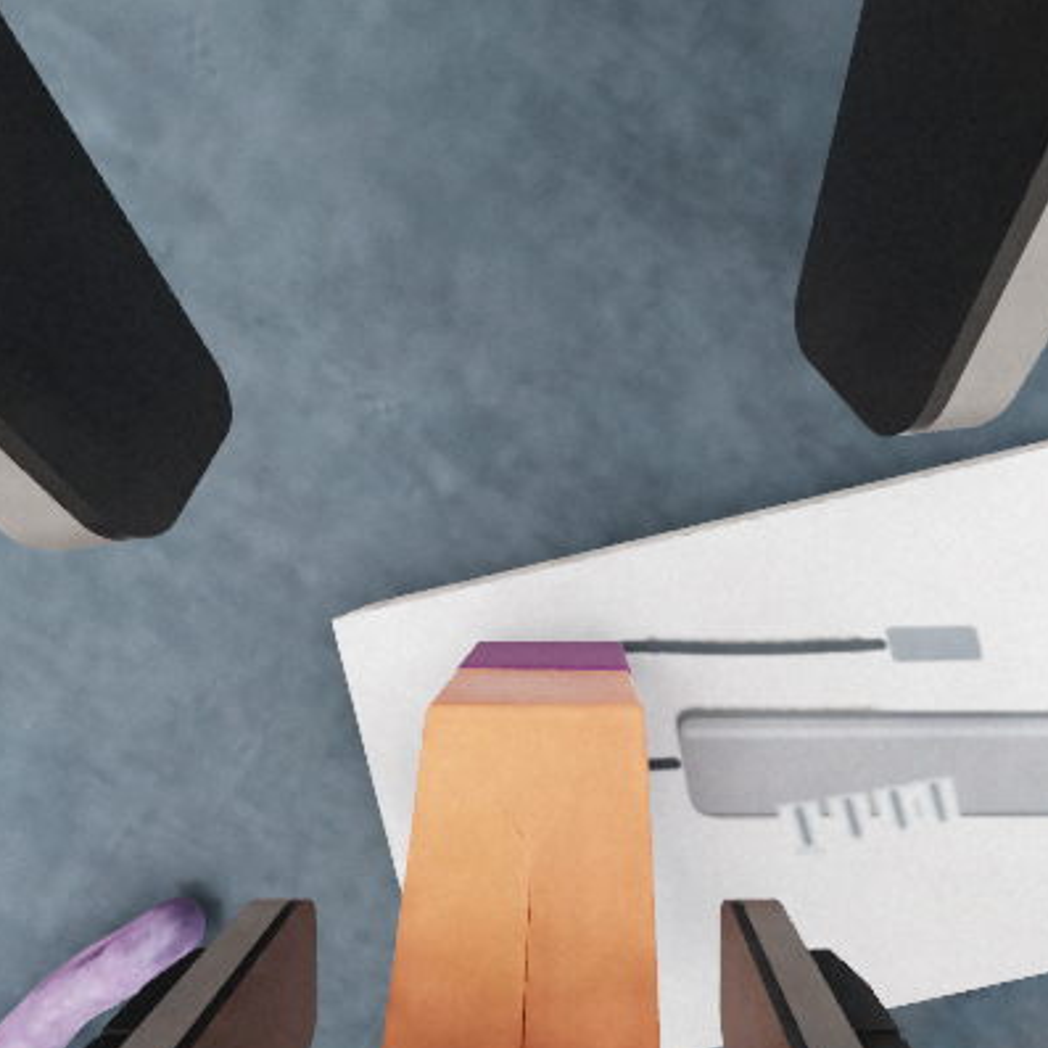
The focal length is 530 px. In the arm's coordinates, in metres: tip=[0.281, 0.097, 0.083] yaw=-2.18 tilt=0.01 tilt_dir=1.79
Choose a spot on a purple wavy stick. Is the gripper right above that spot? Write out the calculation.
Purple wavy stick: pixel (101, 978)
Going straight down, the gripper lands at: (522, 935)
Gap right in the picture ≈ -0.102 m
Gap up in the picture ≈ -0.047 m
Picture right, in the arm's axes = (cos(yaw), sin(yaw)) = (cos(-2.18), sin(-2.18)) = (-0.572, -0.820)
Picture up, in the arm's axes = (-sin(yaw), cos(yaw)) = (0.820, -0.572)
Move = gap right × picture right + gap up × picture up = -0.102 × (-0.572, -0.820) + (-0.047) × (0.820, -0.572) = (0.020, 0.111) m
Goal = tip + move = (0.281, 0.097) + (0.020, 0.111) = (0.301, 0.208) m
Distance to move = √(0.020² + 0.111²) = 0.113 m
Lined up (within 0.02 m)? 0.113 ≥ 0.02, so no
